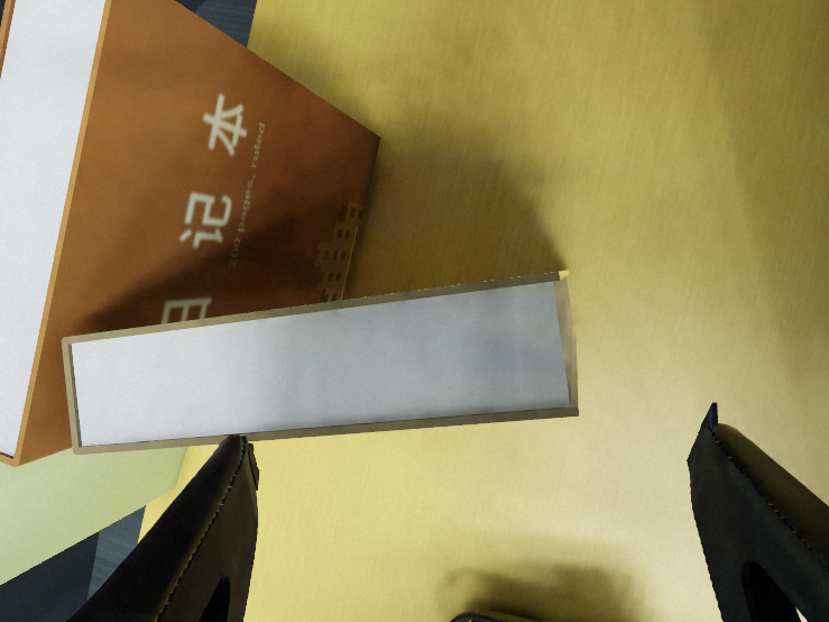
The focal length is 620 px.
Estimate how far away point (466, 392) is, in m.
0.17
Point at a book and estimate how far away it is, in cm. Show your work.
Position in the image: (300, 375)
Opposite edges: (315, 303), (329, 435)
Size in the image = √((329 − 315)² + (435 − 303)²) = 133 px
Real size ≈ 3.8 cm
Depth = focal length × real size ÷ size in the image = 620 × 3.8 ÷ 133 = 17.7 cm
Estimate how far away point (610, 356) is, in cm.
41.7
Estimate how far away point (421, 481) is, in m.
0.45
